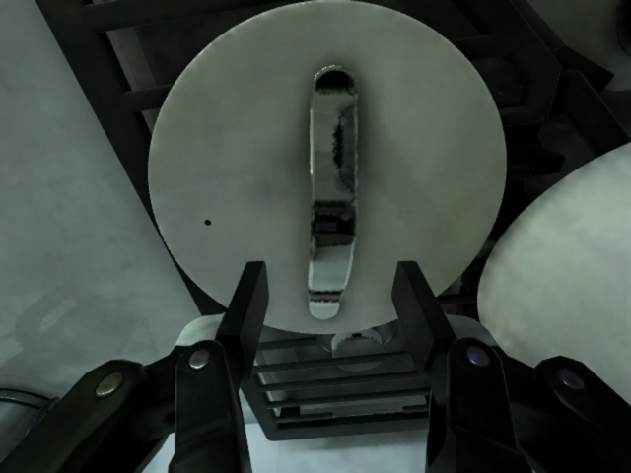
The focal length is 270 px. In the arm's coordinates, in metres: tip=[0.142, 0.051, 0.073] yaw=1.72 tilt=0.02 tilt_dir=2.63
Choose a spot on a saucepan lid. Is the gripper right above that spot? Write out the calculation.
Saucepan lid: at (282, 117)
Where the gripper would land: (328, 247)
Offset right in the picture ~ -0.022 m
Offset up in the picture ~ 0.055 m
Picture right, in the arm's axes = (cos(yaw), sin(yaw)) = (cos(1.72), sin(1.72)) = (-0.149, 0.989)
Picture up, in the arm's axes = (-sin(yaw), cos(yaw)) = (-0.989, -0.149)
Move = offset right * picture right + offset up * picture up = -0.022 * (-0.149, 0.989) + 0.055 * (-0.989, -0.149) = (-0.051, -0.030) m
Goal = tip + move = (0.142, 0.051) + (-0.051, -0.030) = (0.091, 0.021) m
Distance to move = sqrt((-0.051)**2 + (-0.030)**2) = 0.059 m
Lined up (within 0.02 m)? 0.059 >= 0.02, so no
